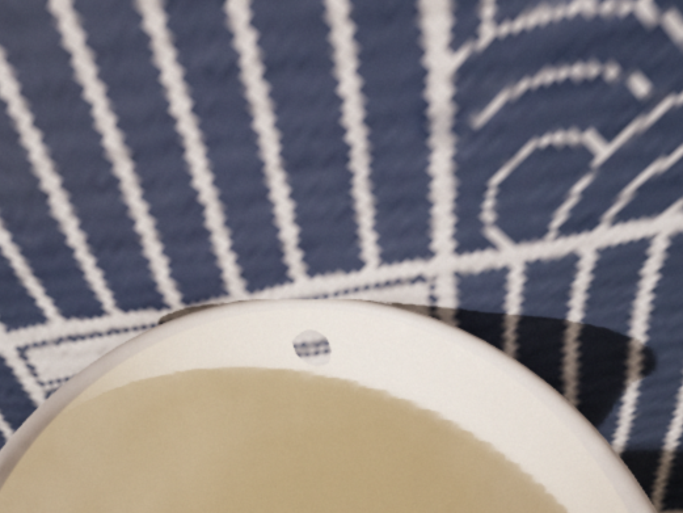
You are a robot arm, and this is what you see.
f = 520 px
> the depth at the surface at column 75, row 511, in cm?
roughly 6.9 centimetres
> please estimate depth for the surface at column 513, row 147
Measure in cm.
roughly 7.5 centimetres
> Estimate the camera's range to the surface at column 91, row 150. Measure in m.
roughly 0.071 metres
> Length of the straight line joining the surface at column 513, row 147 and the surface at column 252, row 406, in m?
roughly 0.061 metres
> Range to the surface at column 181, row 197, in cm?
roughly 7.6 centimetres
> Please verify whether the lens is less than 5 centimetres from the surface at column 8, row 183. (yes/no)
no
